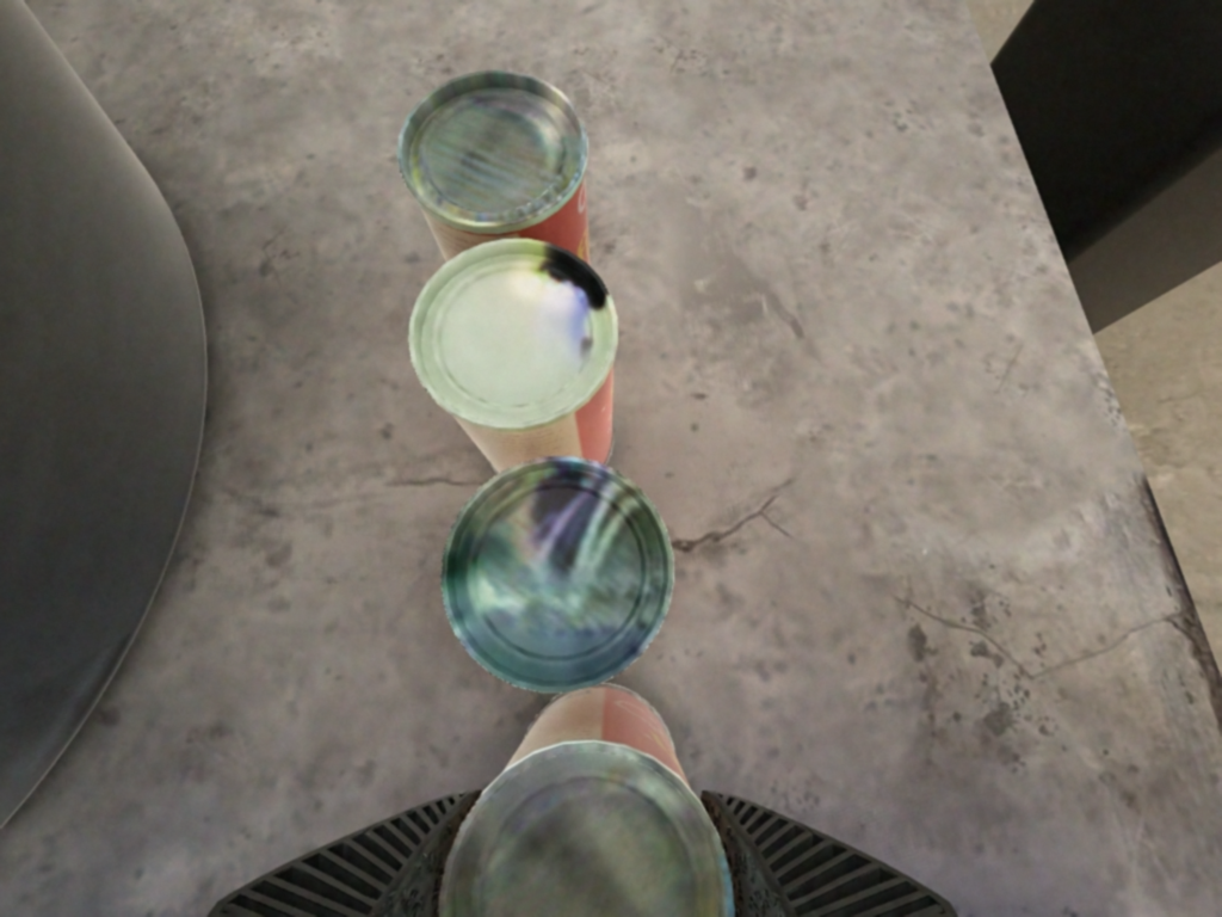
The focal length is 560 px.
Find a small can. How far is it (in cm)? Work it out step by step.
Position in the image: (578, 548)
Endpoints: (557, 456), (557, 692)
Apparent size = 692 - 456 = 236 px
Real size ≈ 5.1 cm
Distance from the camera = focal length * real size / apparent size = 560 * 5.1 / 236 = 12.1 cm
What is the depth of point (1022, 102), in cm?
35.6
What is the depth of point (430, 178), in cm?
15.2
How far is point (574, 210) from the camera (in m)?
0.159
